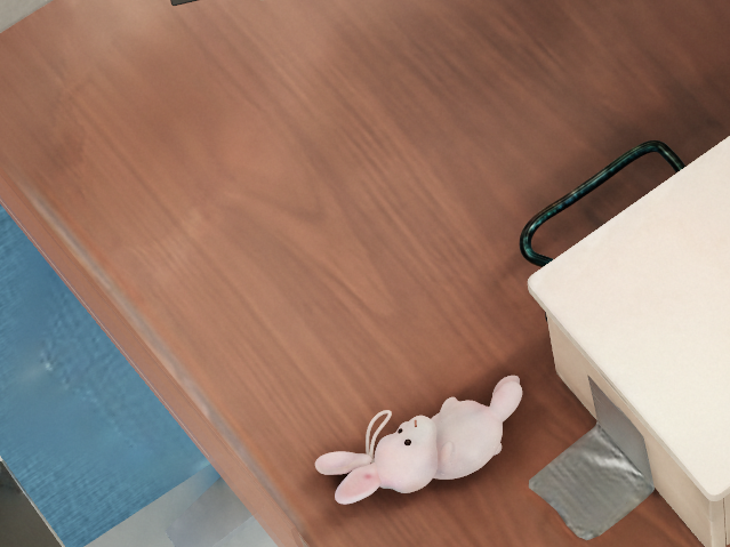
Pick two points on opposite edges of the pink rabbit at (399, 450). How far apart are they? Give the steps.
True size ~ 9.9 cm
Endpoints: (321, 472), (502, 422)
Size in the image = sqrt((502 - 321)**2 + (472 - 422)**2) = 188 px
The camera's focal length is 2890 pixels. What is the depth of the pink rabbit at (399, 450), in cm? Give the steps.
Distance = focal length * true size / size in the image = 2890 * 9.9 / 188 = 152.2 cm
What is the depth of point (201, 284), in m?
1.602
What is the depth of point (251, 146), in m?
1.645
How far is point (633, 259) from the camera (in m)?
1.476
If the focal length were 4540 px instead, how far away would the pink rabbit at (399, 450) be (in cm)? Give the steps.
Distance = focal length * true size / size in the image = 4540 * 9.9 / 188 = 239.1 cm
